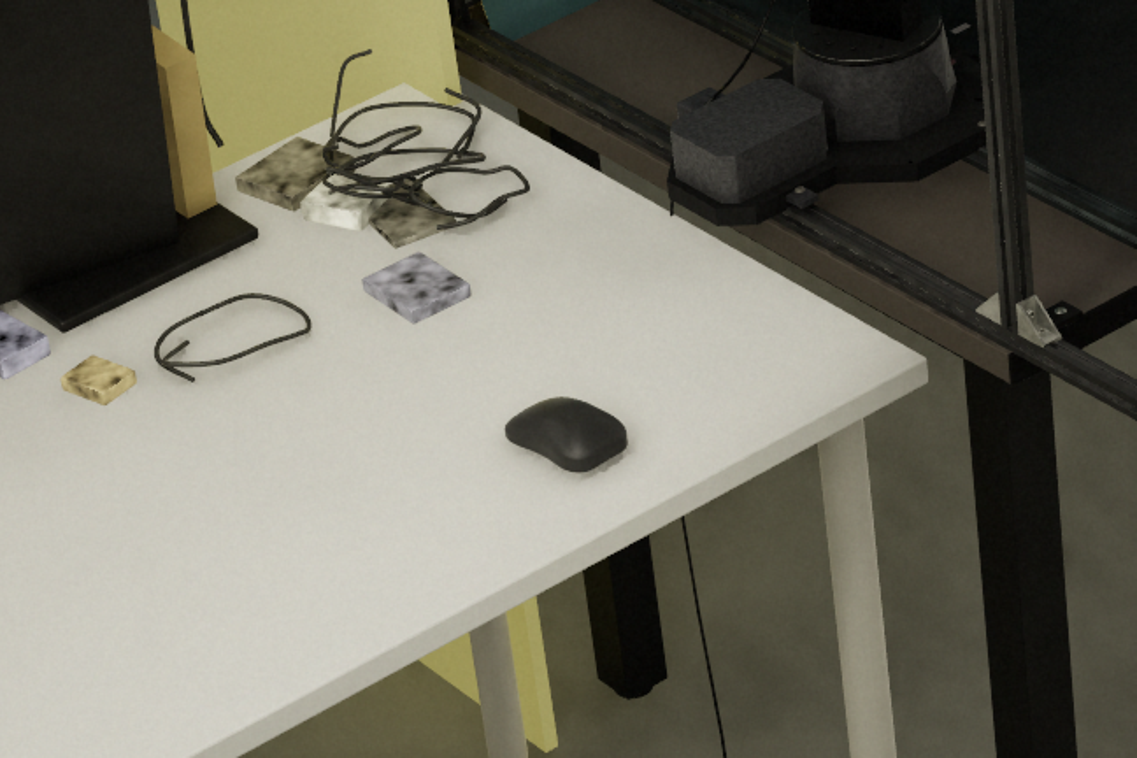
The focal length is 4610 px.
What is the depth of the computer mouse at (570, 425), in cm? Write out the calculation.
Real size ≈ 5.5 cm
Opposite edges: (552, 463), (583, 401)
Size in the image = sqrt((583 - 552)^2 + (463 - 401)^2) = 69 px
Depth = focal length * real size / size in the image = 4610 * 5.5 / 69 = 367.5 cm
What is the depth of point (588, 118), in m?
3.963
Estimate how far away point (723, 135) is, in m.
3.749
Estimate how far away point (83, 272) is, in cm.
385.8
